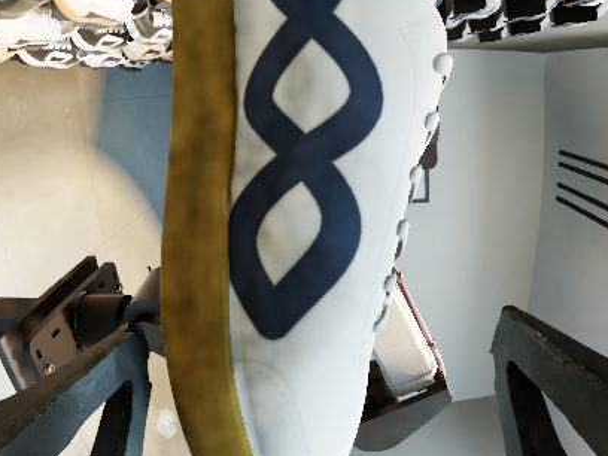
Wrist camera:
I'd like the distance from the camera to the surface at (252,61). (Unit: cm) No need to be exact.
The camera is 11 centimetres from the surface at (252,61).
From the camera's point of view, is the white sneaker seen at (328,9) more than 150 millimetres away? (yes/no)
no
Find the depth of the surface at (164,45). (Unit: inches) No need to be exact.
48 inches.
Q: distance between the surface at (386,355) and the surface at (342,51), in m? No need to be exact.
0.34 metres
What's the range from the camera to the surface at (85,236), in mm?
Approximately 1478 millimetres.
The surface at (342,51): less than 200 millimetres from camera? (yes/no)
yes
